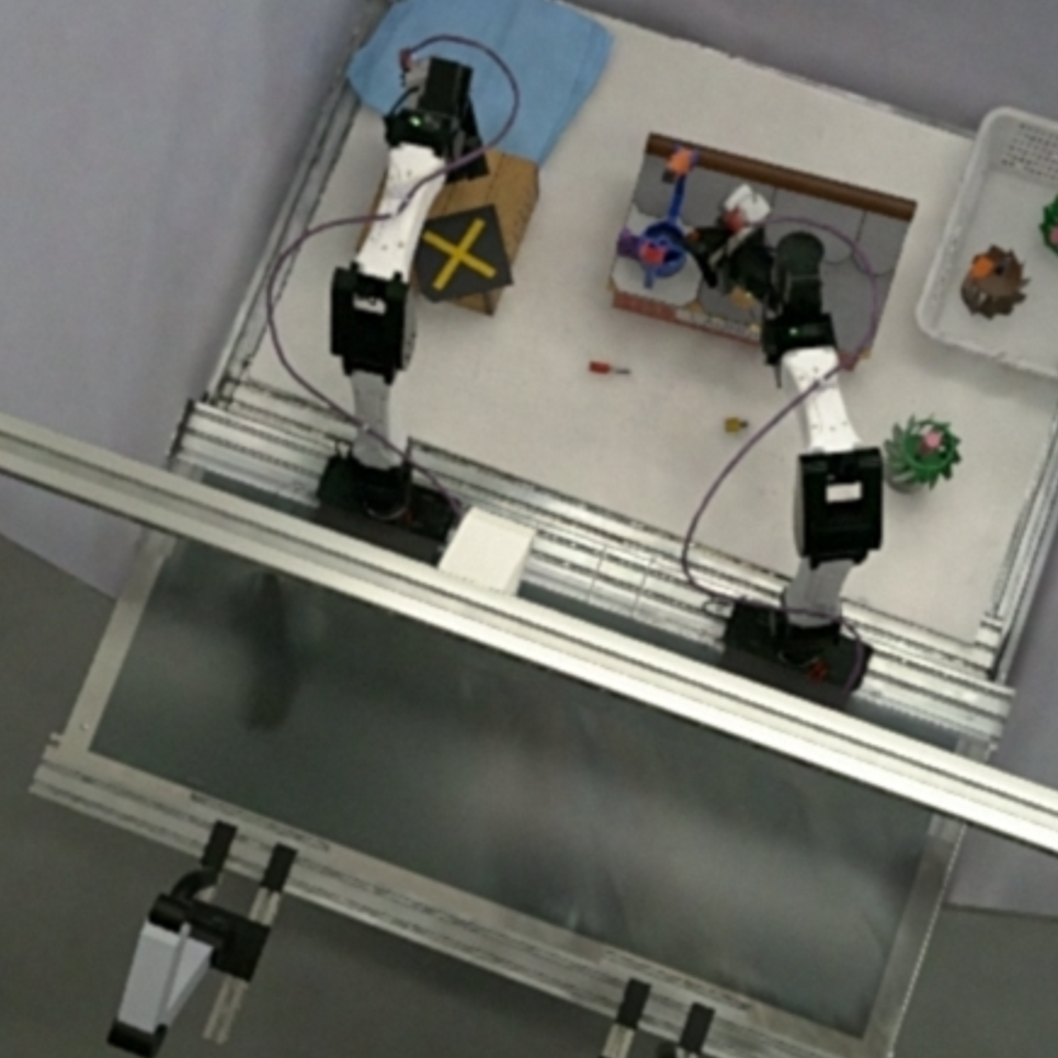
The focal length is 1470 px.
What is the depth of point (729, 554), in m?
2.07
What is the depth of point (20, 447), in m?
1.11
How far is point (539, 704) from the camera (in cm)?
204.4
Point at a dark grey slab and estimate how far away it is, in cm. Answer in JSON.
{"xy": [459, 256], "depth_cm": 204.0}
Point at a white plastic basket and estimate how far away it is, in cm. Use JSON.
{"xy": [993, 195], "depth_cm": 212.4}
